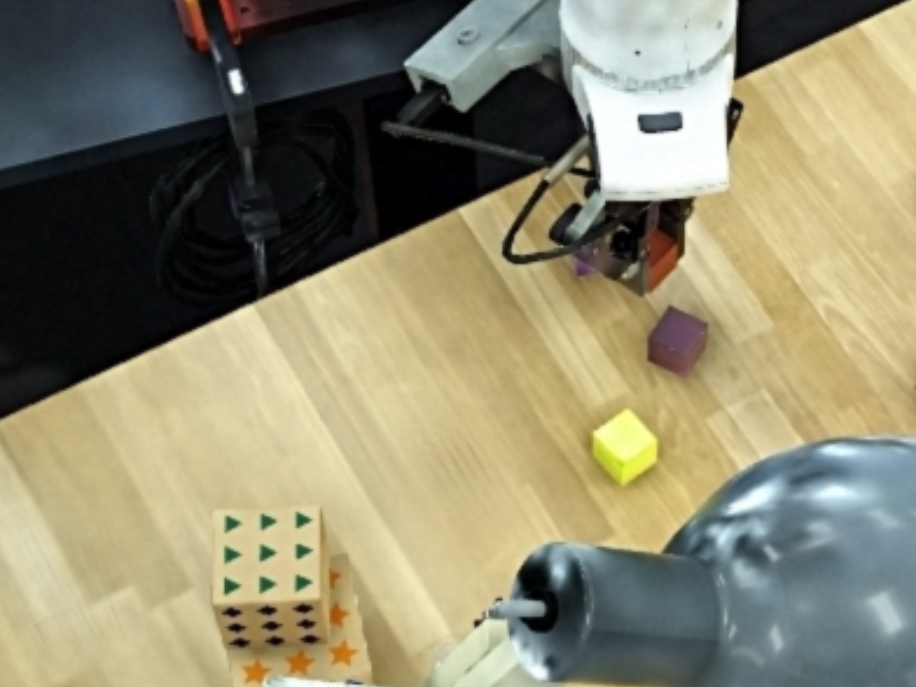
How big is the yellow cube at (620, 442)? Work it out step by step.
Physical span ≈ 3.4 cm
Opposite edges: (604, 425), (645, 469)
Span in pixels = √((645 − 604)² + (469 − 425)²) = 60 px
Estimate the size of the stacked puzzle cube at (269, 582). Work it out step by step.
Physical span ≈ 7.2 cm
Opposite edges: (269, 507), (269, 647)
Span in pixels = 647 − 507 = 140 px
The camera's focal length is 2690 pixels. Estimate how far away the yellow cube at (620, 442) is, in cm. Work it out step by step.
Distance = focal length × physical span / span in pixels = 2690 × 3.4 / 60 = 152.4 cm
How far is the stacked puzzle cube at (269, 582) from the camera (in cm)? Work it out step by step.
Distance = focal length × physical span / span in pixels = 2690 × 7.2 / 140 = 138.3 cm
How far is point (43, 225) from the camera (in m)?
2.46
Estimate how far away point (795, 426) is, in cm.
152.7
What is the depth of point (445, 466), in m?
1.51
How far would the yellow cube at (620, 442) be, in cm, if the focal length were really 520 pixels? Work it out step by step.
Distance = focal length × physical span / span in pixels = 520 × 3.4 / 60 = 29.5 cm
